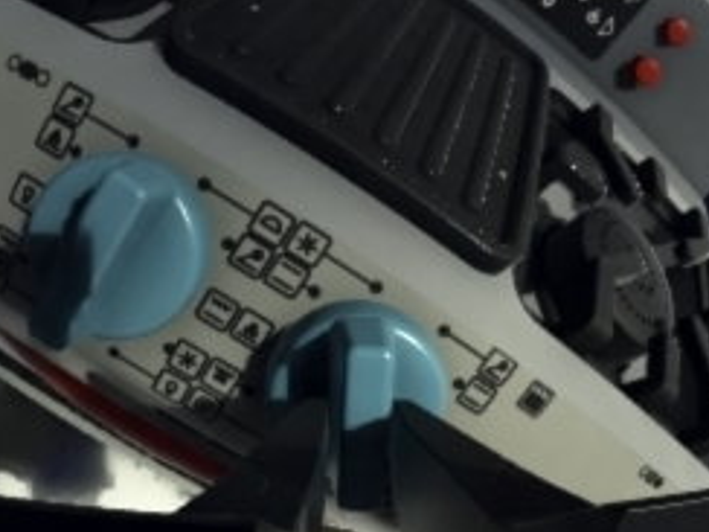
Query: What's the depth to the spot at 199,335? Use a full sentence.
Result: Looking through the camera, the spot at 199,335 is about 4.6 inches away.
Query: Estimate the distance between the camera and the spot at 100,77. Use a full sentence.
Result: The estimated depth of the spot at 100,77 from the camera is 4.2 inches.
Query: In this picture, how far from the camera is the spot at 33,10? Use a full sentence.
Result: The distance between the lens and the spot at 33,10 is 4.2 inches.
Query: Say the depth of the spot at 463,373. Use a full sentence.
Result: From the viewpoint of this photo, the spot at 463,373 is 4.9 inches away.
